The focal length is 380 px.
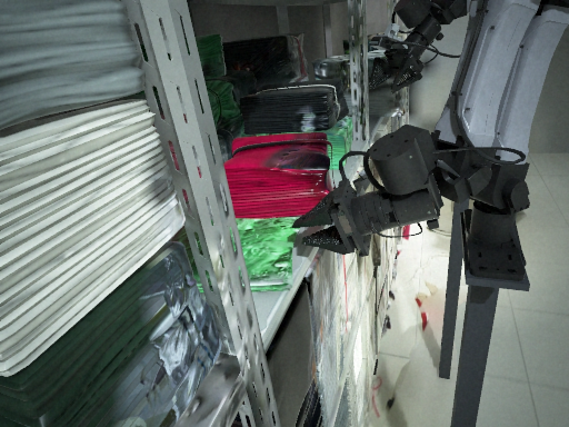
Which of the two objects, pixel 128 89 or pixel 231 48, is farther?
pixel 231 48

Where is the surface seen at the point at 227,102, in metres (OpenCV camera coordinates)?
(-0.161, -0.311, 1.056)

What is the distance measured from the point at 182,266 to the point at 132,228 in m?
0.081

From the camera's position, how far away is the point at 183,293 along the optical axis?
0.384 meters

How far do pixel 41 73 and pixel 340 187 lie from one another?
0.383 meters

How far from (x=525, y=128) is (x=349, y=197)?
0.835 ft

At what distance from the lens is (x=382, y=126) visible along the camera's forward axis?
1489 mm

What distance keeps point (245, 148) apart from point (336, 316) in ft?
1.485

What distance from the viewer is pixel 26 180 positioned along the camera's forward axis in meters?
0.235

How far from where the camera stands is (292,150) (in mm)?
812

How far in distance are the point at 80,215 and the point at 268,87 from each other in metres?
0.900

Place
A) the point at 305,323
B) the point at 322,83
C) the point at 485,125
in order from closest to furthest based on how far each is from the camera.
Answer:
the point at 485,125 → the point at 305,323 → the point at 322,83

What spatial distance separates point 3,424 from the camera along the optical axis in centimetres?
27.3

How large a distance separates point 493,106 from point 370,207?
198mm

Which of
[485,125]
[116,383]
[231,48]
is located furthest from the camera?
[231,48]

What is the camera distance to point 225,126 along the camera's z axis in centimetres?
110.6

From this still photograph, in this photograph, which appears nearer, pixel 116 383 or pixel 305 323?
pixel 116 383

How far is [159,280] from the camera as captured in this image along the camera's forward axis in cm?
35.0

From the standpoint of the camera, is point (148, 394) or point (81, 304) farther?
point (148, 394)

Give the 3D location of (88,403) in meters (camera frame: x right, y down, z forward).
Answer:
(-0.145, 0.140, 0.278)

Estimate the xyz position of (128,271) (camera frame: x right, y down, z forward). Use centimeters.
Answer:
(-13.2, 4.9, 31.8)

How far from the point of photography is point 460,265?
4.307ft

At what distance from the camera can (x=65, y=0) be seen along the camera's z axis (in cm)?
25.6
